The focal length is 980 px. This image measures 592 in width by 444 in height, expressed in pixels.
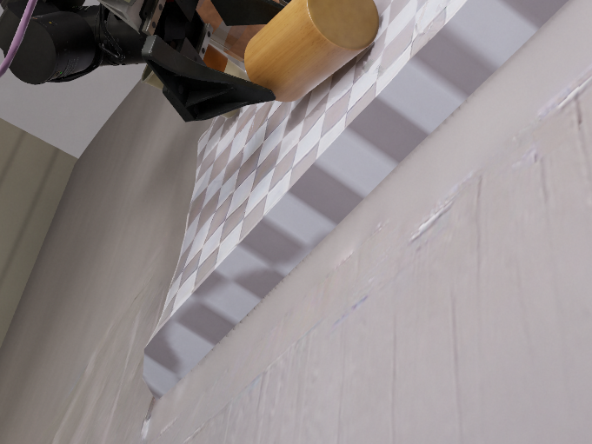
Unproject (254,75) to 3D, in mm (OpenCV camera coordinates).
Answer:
(-38, -132, 880)

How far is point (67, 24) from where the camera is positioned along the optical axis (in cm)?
85.8

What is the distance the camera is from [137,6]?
2.763ft

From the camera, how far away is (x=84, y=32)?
0.872 meters

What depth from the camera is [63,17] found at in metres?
0.863

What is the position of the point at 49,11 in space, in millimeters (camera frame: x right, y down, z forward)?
(-221, -189, 877)

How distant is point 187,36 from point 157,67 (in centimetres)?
9.9

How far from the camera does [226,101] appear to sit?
88.5cm

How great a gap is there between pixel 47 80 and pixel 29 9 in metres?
0.082

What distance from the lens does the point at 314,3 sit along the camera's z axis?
79.6 cm

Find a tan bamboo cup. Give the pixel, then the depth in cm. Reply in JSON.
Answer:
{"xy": [315, 37], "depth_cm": 79.8}

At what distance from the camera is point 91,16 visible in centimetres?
90.2

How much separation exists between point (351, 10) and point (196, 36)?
18.2cm

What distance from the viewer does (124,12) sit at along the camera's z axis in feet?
2.714

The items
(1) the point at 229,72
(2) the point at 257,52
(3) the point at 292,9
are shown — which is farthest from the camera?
(1) the point at 229,72

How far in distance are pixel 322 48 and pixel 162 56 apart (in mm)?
136

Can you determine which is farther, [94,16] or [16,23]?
[94,16]

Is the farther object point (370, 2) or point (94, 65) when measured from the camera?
point (94, 65)
